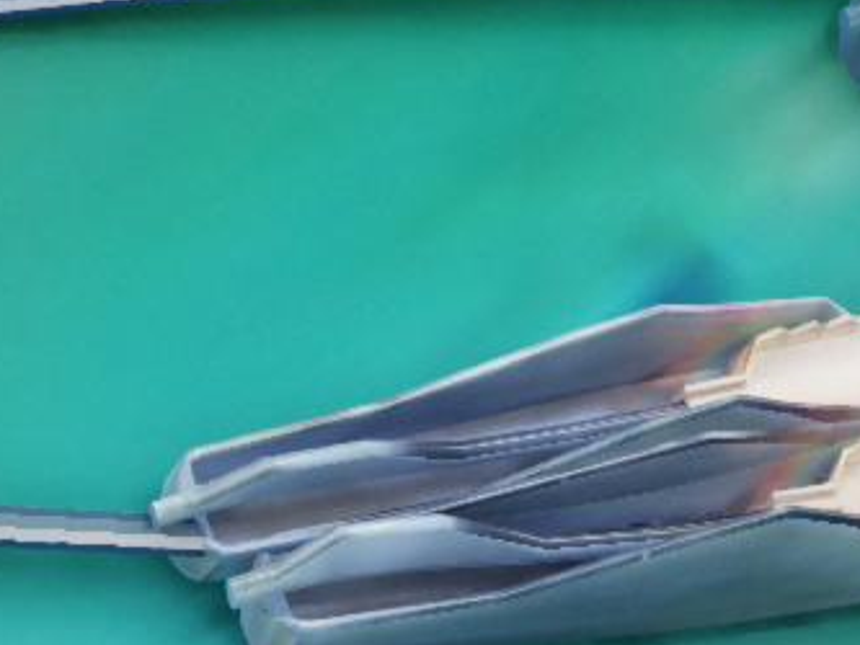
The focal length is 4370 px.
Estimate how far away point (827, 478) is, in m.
0.686
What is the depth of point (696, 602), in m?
0.660
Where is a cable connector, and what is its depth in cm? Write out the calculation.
Position in the image: (393, 561)
Endpoints: (563, 335), (609, 636)
Span in pixels = √((609 − 563)² + (636 − 335)²) = 304 px
True span ≈ 4.6 cm
Distance from the camera = focal length × true span ÷ span in pixels = 4370 × 4.6 ÷ 304 = 66.1 cm
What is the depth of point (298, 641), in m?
0.634
